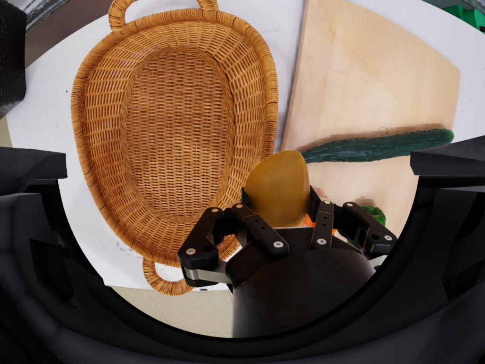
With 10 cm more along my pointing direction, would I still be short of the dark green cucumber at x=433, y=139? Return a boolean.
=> False
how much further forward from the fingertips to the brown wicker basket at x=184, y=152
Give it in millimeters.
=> 120 mm
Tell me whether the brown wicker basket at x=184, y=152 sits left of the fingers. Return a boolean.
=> True
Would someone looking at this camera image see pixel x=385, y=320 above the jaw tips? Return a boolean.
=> False
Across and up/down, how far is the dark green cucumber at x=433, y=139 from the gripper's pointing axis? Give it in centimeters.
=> 28.2 cm to the right / 6.4 cm up
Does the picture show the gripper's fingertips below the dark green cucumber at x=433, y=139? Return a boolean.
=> True
